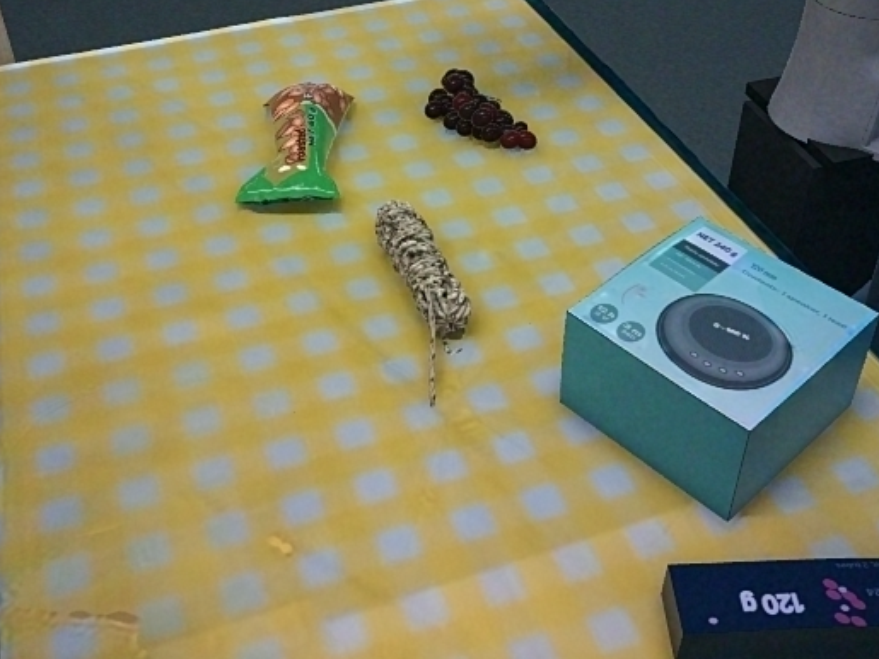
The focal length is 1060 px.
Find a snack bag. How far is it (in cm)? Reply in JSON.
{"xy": [301, 156], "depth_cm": 105.6}
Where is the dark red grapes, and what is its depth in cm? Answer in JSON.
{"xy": [477, 116], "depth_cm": 110.4}
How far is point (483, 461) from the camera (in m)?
0.79
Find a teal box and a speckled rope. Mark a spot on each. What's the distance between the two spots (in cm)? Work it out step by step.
Teal box: pixel (751, 388), depth ≈ 71.2 cm
Speckled rope: pixel (407, 251), depth ≈ 92.8 cm
Gap across the image ≈ 25.2 cm
Depth gap = 92.8 - 71.2 = 21.6 cm
Straight-line distance = sqrt(gap across the image^2 + depth gap^2) = sqrt(25.2^2 + 21.6^2) = 33.2 cm
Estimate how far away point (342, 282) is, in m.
0.96
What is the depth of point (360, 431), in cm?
81.9
